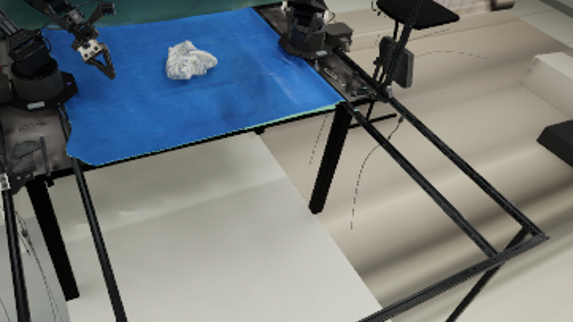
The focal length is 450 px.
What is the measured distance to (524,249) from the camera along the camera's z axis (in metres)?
1.163

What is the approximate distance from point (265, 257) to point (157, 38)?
993 mm

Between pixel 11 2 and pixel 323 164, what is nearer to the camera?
pixel 11 2

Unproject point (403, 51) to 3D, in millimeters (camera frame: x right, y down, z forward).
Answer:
(385, -367, 1498)

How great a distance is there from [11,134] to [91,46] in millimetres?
378

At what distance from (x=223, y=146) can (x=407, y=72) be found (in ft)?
3.758

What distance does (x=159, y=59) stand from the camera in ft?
5.099

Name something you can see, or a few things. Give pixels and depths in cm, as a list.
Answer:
- white towel (181,67): 146.9 cm
- black block (556,137): 269.4 cm

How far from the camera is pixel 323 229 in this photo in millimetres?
2071

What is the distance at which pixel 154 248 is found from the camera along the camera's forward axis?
185.5 centimetres

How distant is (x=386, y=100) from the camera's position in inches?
61.89

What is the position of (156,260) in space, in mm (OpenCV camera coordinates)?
(-535, 403, 1814)

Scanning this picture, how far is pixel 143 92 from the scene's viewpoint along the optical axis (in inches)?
55.35

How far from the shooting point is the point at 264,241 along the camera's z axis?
196.8 cm

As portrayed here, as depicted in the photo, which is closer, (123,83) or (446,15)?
(123,83)

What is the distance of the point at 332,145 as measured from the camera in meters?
1.814

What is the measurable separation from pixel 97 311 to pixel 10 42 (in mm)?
998
